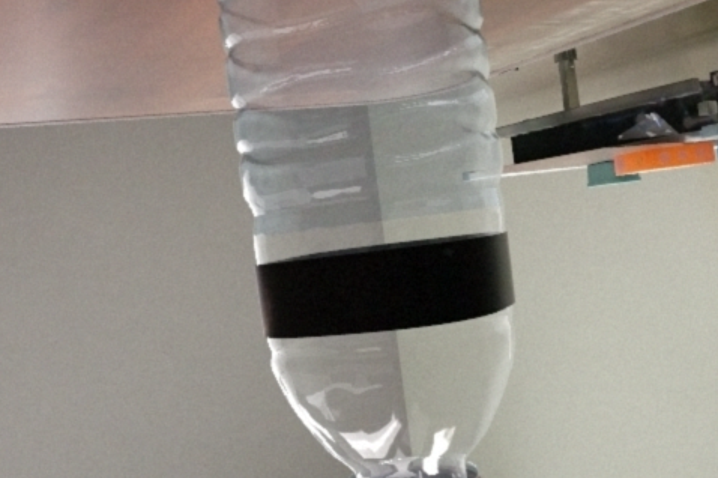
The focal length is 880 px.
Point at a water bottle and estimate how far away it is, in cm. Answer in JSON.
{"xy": [371, 338], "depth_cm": 18.1}
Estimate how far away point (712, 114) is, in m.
1.772
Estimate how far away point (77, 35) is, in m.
0.299
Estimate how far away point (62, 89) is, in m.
0.391
